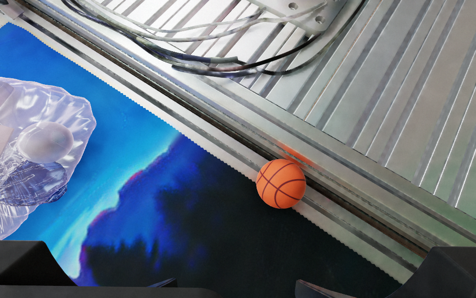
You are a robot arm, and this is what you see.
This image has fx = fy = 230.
### How far into the scene is the small orange basketball, counting from the camera? A rough figure will do.
About 0.26 m.

### Would you mind estimating how wide the small orange basketball is? A rough figure will do.
About 0.06 m.

